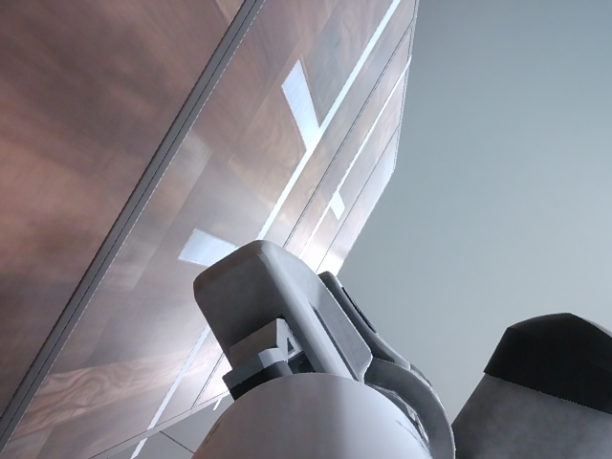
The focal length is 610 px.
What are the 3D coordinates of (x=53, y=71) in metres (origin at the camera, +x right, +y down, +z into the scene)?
(-0.091, -0.057, 0.218)

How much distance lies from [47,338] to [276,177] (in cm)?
29.9

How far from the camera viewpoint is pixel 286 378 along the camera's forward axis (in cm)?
13.0

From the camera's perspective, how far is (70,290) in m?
0.314

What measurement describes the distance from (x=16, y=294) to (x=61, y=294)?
0.125 ft

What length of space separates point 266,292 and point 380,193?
141.1cm

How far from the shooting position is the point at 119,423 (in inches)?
20.09

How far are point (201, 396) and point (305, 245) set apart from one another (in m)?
0.276

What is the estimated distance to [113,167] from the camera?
0.291 meters

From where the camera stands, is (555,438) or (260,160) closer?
(555,438)

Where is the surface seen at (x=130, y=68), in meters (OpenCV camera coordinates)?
(-0.076, -0.070, 0.262)

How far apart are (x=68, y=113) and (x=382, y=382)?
187mm

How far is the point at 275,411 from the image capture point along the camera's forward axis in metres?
0.101

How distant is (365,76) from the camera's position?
708 mm

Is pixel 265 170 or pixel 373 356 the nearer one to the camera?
pixel 373 356

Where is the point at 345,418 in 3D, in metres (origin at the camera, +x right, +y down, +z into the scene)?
(0.006, 0.030, 0.097)

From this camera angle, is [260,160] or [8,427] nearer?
[8,427]

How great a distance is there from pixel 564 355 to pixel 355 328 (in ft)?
0.414

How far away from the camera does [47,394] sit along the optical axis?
0.352 meters

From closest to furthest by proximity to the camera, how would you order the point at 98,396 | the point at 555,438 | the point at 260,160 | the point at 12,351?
the point at 12,351 < the point at 555,438 < the point at 98,396 < the point at 260,160

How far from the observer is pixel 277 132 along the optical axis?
505 mm

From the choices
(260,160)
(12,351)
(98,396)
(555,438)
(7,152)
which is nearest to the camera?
(7,152)

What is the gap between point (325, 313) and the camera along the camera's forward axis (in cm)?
29.1
